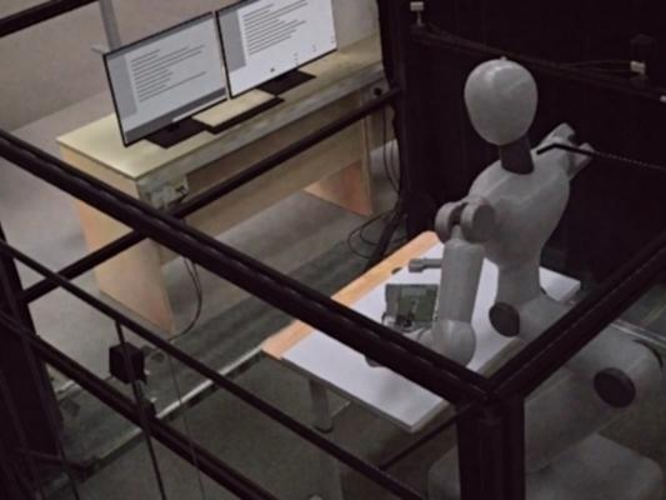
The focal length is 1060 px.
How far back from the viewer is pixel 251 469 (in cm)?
367.6

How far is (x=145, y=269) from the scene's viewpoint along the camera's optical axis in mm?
4289

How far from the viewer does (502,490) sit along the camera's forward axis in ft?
4.813

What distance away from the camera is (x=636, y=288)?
1.596 meters

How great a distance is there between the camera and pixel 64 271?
334.1 centimetres

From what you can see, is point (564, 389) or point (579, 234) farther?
point (579, 234)

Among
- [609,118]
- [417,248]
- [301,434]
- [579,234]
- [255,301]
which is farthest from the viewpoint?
[255,301]

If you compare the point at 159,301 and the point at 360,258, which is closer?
the point at 159,301

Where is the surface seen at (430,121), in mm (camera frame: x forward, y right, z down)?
(4627, 426, -560)

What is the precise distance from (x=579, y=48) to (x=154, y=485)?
2168mm

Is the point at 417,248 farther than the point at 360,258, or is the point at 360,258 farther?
the point at 360,258

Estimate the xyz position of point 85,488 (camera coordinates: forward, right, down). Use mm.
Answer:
(3686, -860, 827)

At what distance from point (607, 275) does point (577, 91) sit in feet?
2.775

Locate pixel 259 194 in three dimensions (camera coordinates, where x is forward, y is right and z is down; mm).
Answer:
(4486, -312, -235)

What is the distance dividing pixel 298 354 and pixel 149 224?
49.14 inches

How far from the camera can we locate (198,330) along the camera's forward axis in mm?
4401

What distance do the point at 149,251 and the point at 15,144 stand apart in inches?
76.66

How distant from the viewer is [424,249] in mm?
3513

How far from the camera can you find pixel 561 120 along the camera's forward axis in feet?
13.191

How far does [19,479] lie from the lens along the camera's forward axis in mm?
3341

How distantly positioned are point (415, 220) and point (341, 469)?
52.64 inches

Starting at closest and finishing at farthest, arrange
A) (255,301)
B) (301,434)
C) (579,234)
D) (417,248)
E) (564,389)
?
(301,434) → (564,389) → (417,248) → (579,234) → (255,301)

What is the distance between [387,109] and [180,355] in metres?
3.485
